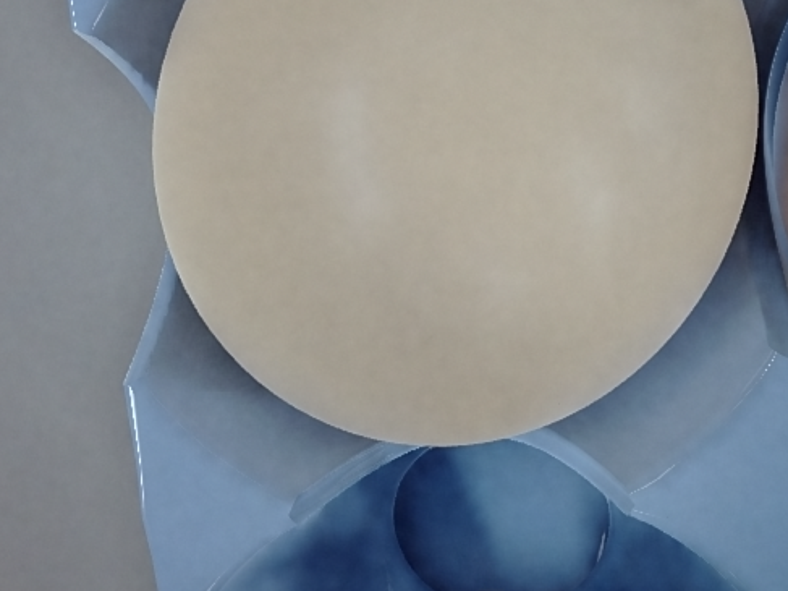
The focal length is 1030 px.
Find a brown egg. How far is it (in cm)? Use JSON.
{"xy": [343, 146], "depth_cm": 5.2}
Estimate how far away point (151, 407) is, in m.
0.076
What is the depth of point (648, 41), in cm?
5.1
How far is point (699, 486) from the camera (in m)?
0.075
